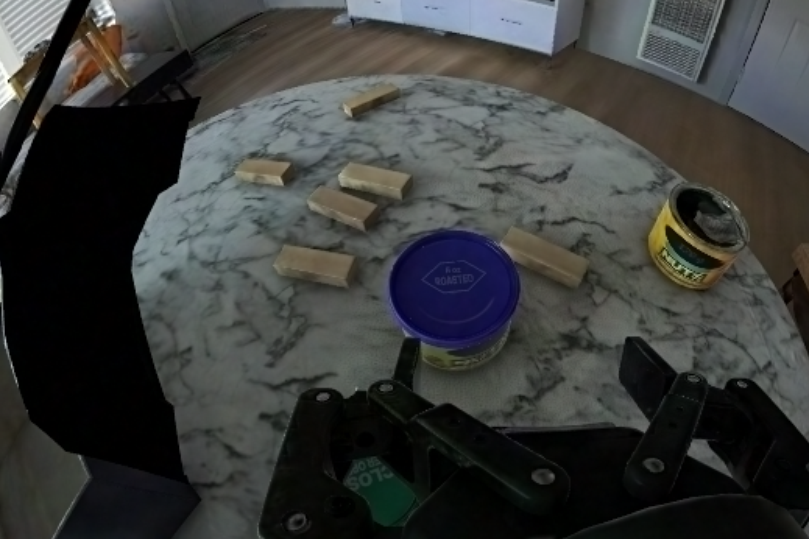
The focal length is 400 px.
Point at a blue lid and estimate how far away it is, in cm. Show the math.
Pixel: (460, 271)
Endpoints: (386, 289), (520, 289)
Size in pixels = 520 - 386 = 134 px
True size ≈ 8.6 cm
Distance from the camera = focal length × true size / size in pixels = 400 × 8.6 / 134 = 25.7 cm
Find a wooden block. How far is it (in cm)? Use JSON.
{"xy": [356, 215], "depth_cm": 35.4}
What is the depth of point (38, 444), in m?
0.235
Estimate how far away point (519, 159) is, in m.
0.417
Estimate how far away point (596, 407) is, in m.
0.281
